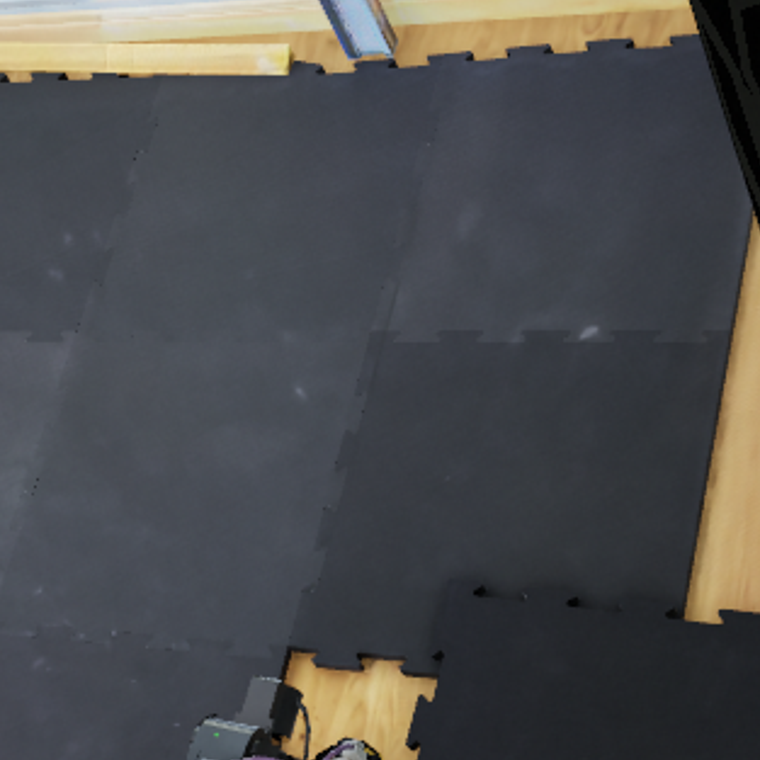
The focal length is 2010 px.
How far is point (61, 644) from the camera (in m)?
2.740
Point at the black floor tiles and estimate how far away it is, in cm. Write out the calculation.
Position in the image: (511, 435)
Edge pixels: (340, 505), (704, 505)
Size in the image = 704 - 340 = 364 px
Physical size ≈ 46.7 cm
Distance from the camera = focal length * physical size / size in the image = 2010 * 46.7 / 364 = 257.9 cm
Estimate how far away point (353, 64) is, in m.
3.065
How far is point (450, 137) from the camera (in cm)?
290.4
